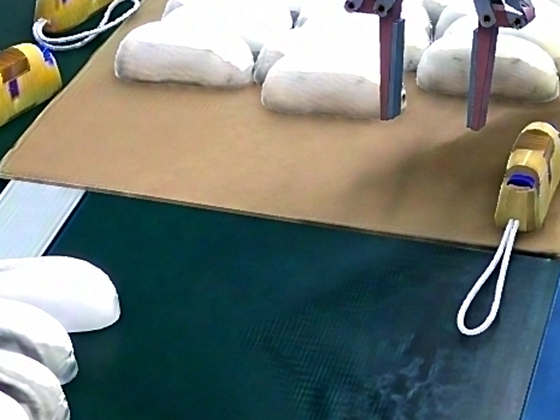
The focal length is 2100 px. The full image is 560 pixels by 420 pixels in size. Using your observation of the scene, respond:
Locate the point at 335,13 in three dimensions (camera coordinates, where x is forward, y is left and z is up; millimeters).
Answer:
(1460, -38, 137)

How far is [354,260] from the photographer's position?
1262 mm

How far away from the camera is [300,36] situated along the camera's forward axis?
1.431 metres

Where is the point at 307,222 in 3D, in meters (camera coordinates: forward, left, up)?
(1.297, -0.017, -0.007)

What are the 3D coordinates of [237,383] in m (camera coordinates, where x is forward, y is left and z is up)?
(1.157, 0.023, -0.095)

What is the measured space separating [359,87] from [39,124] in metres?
0.215

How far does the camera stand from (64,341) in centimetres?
115.5

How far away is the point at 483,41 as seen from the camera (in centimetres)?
122.7

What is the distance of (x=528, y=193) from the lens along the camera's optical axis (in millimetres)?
1268

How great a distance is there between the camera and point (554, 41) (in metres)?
1.439

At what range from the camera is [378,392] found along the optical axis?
1147mm

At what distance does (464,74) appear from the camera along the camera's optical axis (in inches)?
56.07

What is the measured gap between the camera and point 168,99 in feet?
4.710

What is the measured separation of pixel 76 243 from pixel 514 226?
0.266m

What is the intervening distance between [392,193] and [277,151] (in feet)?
0.299

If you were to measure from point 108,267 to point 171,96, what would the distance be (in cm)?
21.2
